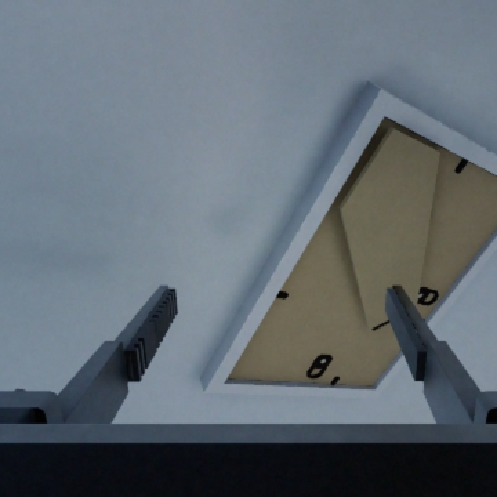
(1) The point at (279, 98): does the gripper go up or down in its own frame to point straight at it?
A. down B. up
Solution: B. up
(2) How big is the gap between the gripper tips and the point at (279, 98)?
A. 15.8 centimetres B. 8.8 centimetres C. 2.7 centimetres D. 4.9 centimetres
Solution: B. 8.8 centimetres
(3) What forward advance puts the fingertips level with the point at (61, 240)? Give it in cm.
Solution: 0.7 centimetres
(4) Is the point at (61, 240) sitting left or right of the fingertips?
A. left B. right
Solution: A. left
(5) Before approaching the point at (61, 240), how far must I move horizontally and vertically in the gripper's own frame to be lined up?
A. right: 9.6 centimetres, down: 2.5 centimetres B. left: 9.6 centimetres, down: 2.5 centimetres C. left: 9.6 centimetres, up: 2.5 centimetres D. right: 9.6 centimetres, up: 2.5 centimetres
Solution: C. left: 9.6 centimetres, up: 2.5 centimetres
